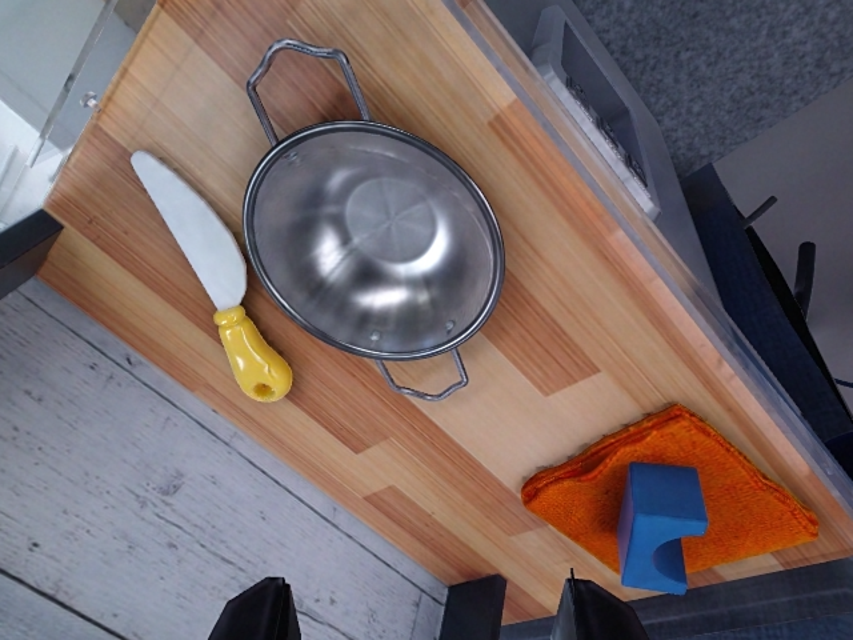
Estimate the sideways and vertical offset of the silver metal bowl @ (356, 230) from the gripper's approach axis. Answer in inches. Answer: 1.2 inches left; 0.8 inches up
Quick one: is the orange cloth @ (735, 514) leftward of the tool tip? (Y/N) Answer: N
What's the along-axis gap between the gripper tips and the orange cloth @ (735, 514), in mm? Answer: 112 millimetres
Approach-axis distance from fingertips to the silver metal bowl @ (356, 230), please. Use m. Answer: 0.146 metres
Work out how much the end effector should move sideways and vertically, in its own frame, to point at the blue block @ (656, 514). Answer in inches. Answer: 3.8 inches right; 3.4 inches down
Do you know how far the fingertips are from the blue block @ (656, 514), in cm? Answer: 15.8 centimetres
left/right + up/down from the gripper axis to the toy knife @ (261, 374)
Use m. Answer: 0.081 metres left; 0.055 metres down
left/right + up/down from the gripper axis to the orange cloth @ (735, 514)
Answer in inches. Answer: 5.8 inches right; 4.4 inches down
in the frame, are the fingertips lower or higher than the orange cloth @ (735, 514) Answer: lower
